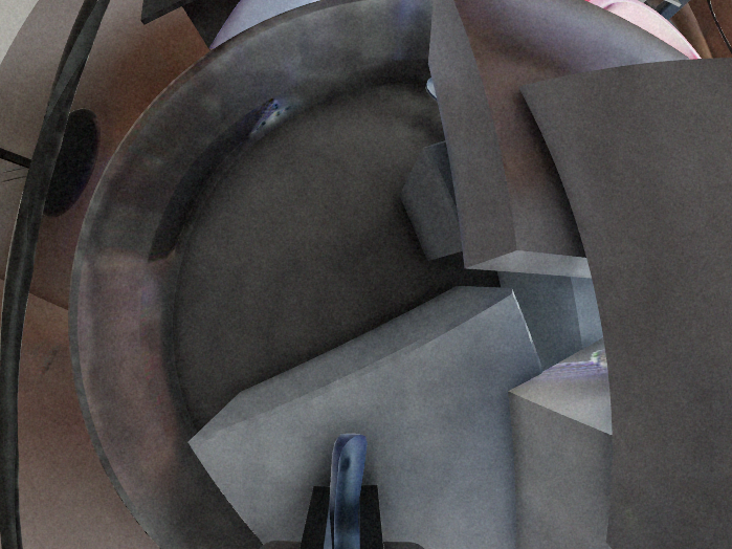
Check which of the small grey carton @ (431,202) and the surface at (235,25) is farther from the camera.

the surface at (235,25)

Compare the depth of the surface at (253,154) and the surface at (489,337); which is closer to the camera?

the surface at (489,337)

Of the surface at (419,19) and the surface at (481,187), which is a longer way from the camera?

the surface at (419,19)

Which is farther away in this picture, the surface at (197,172) or the surface at (675,260)?

the surface at (197,172)

Measure how far the small grey carton @ (431,202) and the surface at (481,187) are from each other. Answer in centimetres. A rough figure will do.

about 5 cm

